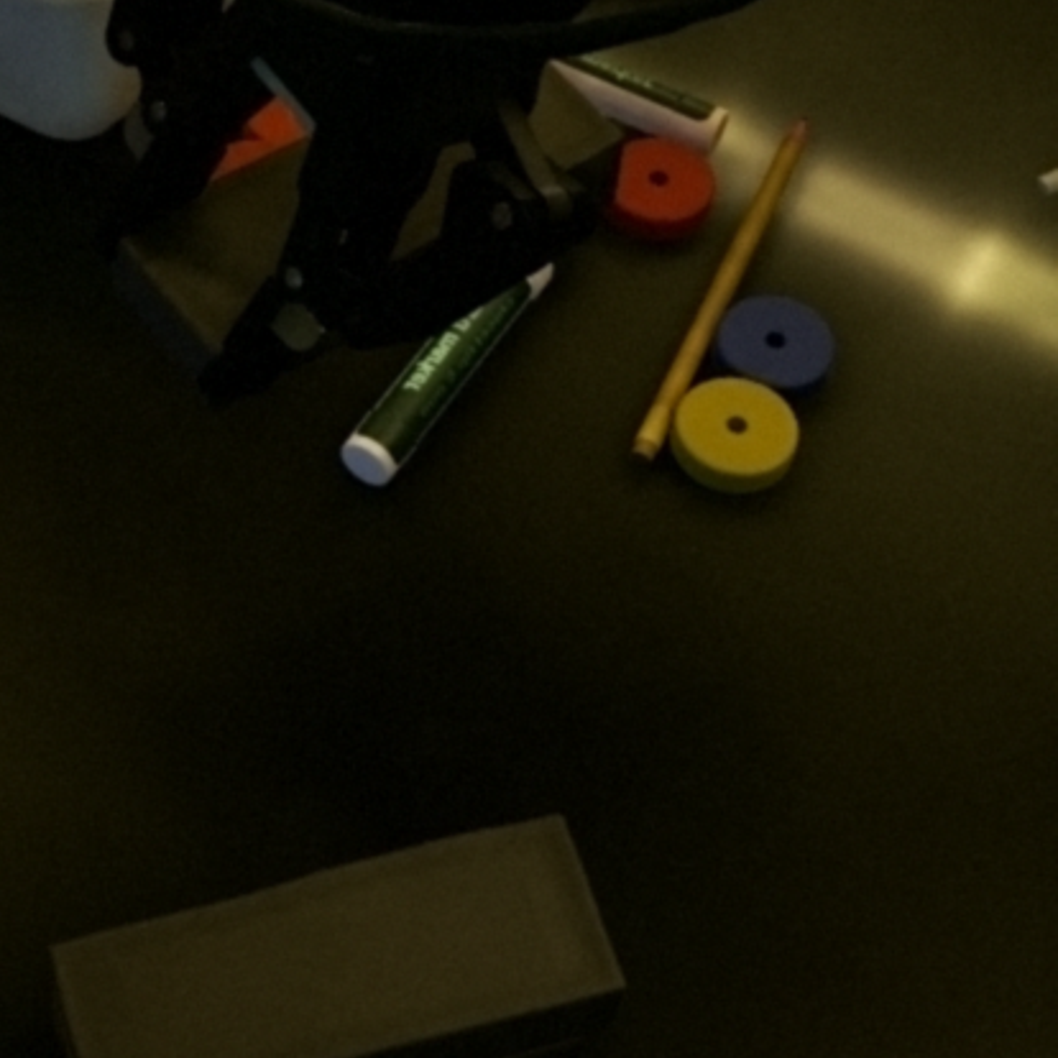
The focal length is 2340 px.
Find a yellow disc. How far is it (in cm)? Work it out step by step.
Position in the image: (716, 453)
Edges: (669, 435), (796, 435)
Apparent span = 796 - 669 = 127 px
Real span ≈ 3.8 cm
Depth = focal length × real span / apparent span = 2340 × 3.8 / 127 = 70.0 cm
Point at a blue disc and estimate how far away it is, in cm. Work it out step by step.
Position in the image: (762, 341)
Edges: (715, 322), (830, 368)
Apparent span = √((830 - 715)² + (368 - 322)²) = 124 px
Real span ≈ 3.7 cm
Depth = focal length × real span / apparent span = 2340 × 3.7 / 124 = 69.8 cm
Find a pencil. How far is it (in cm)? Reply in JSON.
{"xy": [686, 361], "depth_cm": 71.7}
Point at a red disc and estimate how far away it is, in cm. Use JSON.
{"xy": [655, 180], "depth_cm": 76.1}
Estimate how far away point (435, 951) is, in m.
0.559
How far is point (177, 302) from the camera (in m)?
0.567
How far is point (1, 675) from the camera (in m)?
0.663
